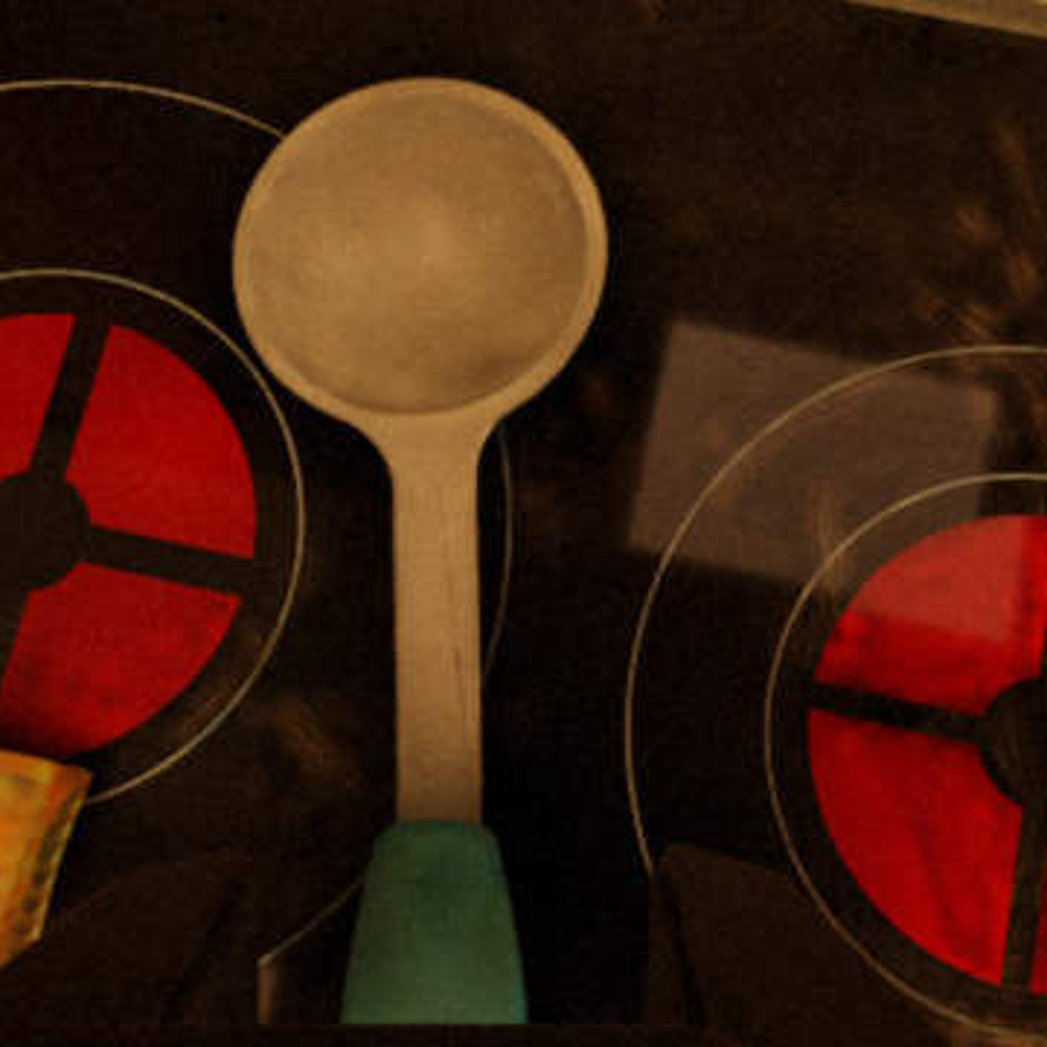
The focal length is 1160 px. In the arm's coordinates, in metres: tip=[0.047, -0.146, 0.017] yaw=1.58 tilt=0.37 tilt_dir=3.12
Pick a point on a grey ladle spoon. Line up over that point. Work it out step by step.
Grey ladle spoon: pixel (469, 280)
Going straight down, the gripper lands at: (468, 939)
Gap right in the picture ≈ 0.000 m
Gap up in the picture ≈ 0.070 m
Picture right, in the arm's axes = (cos(yaw), sin(yaw)) = (cos(1.58), sin(1.58)) = (-0.009, 1.000)
Picture up, in the arm's axes = (-sin(yaw), cos(yaw)) = (-1.000, -0.009)
Move = gap right × picture right + gap up × picture up = 0.000 × (-0.009, 1.000) + 0.070 × (-1.000, -0.009) = (-0.070, -0.001) m
Target = tip + move = (0.047, -0.146) + (-0.070, -0.001) = (-0.023, -0.147) m
Distance to move = √((-0.070)² + (-0.001)²) = 0.070 m
Lined up to begin with (within 0.02 m)? 0.070 ≥ 0.02, so no
